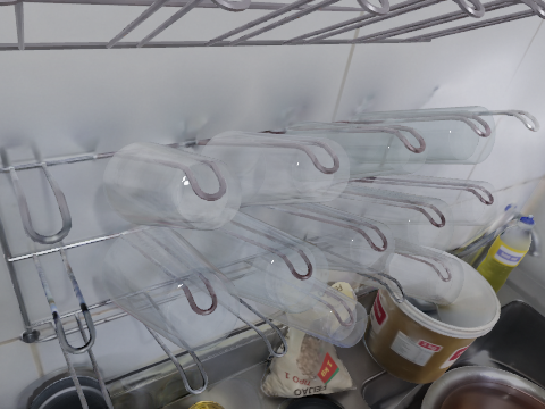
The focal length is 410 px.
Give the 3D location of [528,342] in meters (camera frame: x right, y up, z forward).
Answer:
(0.579, -0.313, 0.947)

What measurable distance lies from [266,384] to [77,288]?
0.474 m

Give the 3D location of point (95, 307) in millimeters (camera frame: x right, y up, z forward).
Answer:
(-194, -113, 441)

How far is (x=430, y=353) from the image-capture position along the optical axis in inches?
26.06

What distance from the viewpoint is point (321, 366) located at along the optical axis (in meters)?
0.629

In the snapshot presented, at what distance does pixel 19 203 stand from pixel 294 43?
0.288m

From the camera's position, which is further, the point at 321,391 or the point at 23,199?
the point at 321,391

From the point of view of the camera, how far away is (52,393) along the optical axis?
1.483ft

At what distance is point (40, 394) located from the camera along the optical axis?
435mm

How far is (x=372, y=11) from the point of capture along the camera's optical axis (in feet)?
0.640

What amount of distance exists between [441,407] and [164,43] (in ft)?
2.765

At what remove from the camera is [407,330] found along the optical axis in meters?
0.659

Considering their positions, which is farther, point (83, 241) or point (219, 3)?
point (83, 241)

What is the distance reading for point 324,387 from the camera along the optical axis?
2.172ft

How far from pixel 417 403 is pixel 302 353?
46.4 cm

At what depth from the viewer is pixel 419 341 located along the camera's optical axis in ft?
2.147

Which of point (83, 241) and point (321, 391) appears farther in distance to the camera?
point (321, 391)

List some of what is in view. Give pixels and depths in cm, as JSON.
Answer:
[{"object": "wire wall rack", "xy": [227, 5], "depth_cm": 15.5}, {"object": "clear glass", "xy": [281, 166], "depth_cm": 25.7}]
